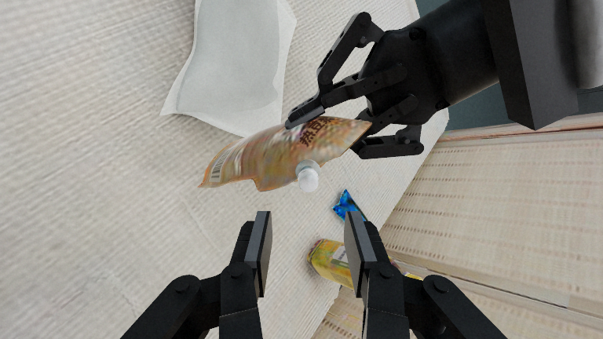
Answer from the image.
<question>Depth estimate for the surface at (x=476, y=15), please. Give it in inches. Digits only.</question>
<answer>7.4</answer>
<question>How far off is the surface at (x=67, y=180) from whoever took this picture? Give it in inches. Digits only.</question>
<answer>12.0</answer>
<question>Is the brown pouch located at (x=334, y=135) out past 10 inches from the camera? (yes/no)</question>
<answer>No</answer>
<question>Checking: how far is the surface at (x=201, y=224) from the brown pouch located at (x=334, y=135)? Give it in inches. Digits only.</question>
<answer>10.6</answer>
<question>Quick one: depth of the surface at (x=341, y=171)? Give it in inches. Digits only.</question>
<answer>23.2</answer>
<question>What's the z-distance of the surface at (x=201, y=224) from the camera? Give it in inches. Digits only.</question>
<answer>15.7</answer>
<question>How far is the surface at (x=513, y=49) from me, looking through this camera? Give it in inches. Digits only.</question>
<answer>6.1</answer>
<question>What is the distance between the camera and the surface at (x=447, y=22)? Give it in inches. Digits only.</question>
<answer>7.6</answer>
